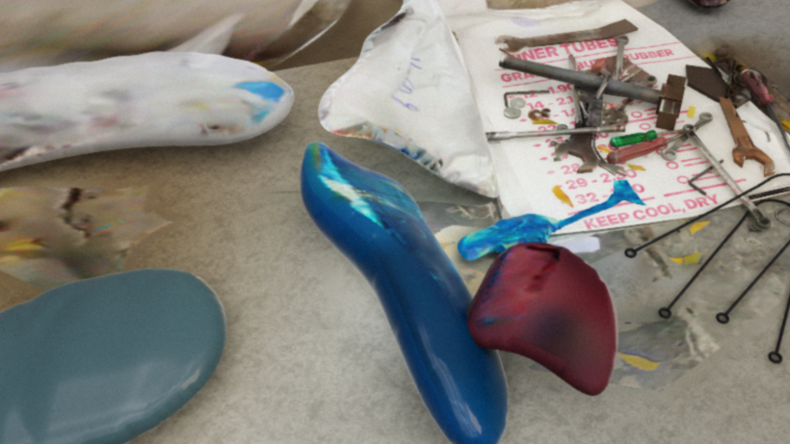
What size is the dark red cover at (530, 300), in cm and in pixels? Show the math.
Real size: about 15.9 cm
Endpoints: (482, 279), (618, 340)
Size in the image = sqrt((618 - 482)^2 + (340 - 279)^2) = 149 px
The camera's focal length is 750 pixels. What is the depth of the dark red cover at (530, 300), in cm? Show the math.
Depth = focal length * real size / size in the image = 750 * 15.9 / 149 = 80.0 cm
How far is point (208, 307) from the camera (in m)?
0.884
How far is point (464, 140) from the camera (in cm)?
109.1
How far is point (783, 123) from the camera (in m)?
1.193
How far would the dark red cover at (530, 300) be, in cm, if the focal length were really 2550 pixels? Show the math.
Depth = focal length * real size / size in the image = 2550 * 15.9 / 149 = 272.1 cm
